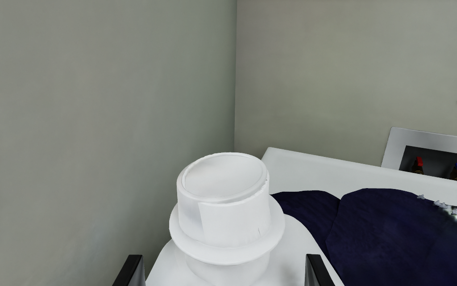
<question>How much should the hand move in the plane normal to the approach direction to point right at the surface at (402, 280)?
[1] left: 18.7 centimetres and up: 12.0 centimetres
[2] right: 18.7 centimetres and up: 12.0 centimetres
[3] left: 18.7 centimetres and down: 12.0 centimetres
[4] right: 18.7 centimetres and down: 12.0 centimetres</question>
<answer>4</answer>
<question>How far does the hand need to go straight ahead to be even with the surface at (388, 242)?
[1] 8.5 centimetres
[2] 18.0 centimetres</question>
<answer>2</answer>
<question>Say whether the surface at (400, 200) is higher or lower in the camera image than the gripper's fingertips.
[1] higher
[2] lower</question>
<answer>1</answer>
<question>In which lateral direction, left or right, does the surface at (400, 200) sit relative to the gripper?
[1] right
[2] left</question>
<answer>1</answer>
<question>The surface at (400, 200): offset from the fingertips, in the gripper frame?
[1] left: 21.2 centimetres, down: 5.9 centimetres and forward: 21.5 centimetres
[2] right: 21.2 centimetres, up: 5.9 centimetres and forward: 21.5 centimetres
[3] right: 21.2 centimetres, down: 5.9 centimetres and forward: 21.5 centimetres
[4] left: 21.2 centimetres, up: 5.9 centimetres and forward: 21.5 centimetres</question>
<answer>3</answer>
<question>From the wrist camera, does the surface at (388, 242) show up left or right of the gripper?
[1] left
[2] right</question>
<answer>2</answer>
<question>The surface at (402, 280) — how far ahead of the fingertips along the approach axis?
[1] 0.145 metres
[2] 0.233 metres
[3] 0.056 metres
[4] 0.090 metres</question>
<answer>1</answer>
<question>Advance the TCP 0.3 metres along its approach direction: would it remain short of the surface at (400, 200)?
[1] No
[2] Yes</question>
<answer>1</answer>
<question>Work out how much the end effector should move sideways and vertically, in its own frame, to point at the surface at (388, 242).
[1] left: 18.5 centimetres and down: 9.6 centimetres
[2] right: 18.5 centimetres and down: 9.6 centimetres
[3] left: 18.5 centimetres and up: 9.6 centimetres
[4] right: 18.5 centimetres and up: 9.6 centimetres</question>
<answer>2</answer>
